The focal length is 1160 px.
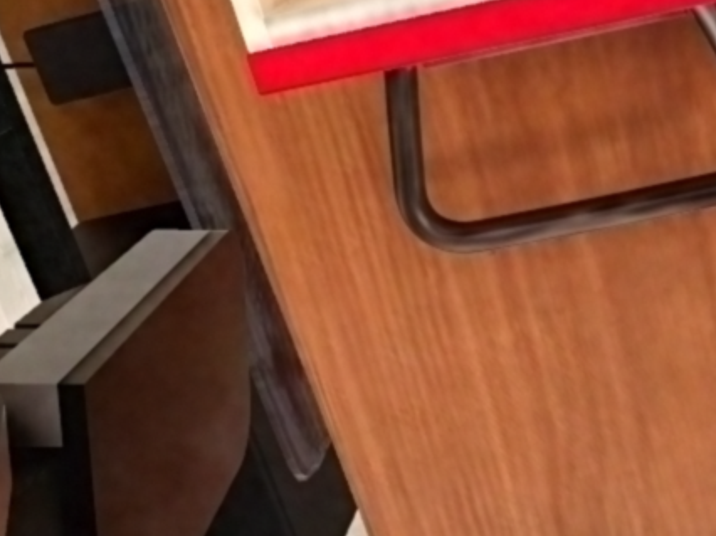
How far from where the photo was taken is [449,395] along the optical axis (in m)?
0.368

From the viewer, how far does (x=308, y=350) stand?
0.375m

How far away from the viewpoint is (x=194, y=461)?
0.311ft

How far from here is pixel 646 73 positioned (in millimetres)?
305

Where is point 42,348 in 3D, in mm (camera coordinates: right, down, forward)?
(-20, 5, 78)

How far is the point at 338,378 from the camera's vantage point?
0.377 m

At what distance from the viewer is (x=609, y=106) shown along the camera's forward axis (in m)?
0.312

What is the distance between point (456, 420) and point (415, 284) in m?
0.049

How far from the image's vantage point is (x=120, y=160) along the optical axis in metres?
0.952

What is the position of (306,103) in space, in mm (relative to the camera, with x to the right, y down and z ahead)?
(-14, -48, 338)

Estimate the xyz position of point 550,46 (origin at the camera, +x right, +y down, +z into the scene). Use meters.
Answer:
(0.052, -0.060, 0.309)

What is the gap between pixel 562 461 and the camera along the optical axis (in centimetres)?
36.7

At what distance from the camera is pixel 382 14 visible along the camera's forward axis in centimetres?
23.2
